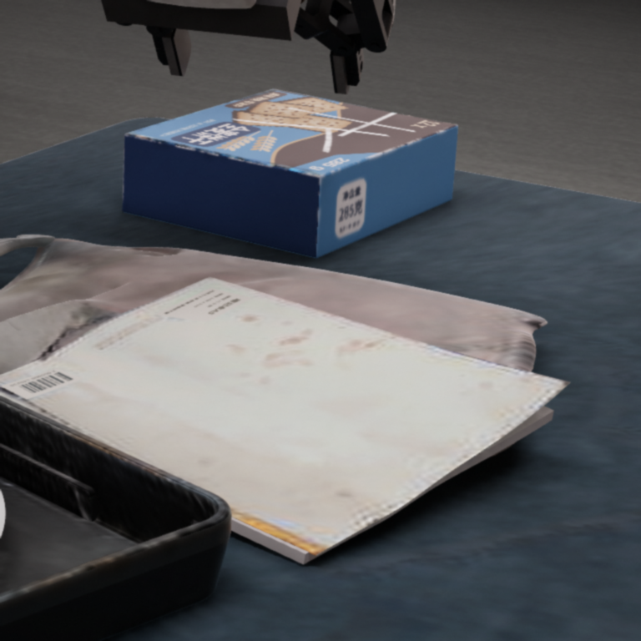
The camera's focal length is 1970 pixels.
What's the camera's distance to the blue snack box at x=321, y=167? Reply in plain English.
It's roughly 113.8 centimetres from the lens.
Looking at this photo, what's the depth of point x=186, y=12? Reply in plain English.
Roughly 92.0 centimetres.
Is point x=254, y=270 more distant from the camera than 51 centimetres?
yes
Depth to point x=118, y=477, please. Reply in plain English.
Point x=118, y=477 sits about 77.3 centimetres away.
